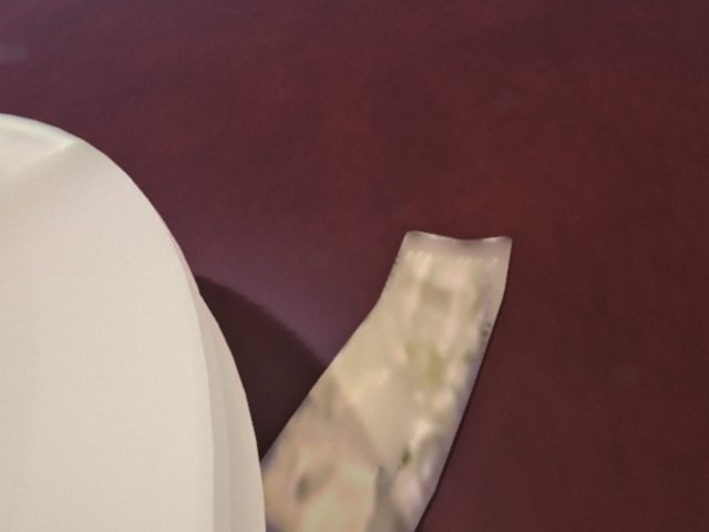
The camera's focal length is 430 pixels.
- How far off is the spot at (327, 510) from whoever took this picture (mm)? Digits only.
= 87
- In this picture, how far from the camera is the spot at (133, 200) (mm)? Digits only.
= 75
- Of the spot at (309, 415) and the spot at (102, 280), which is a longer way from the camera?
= spot at (309, 415)
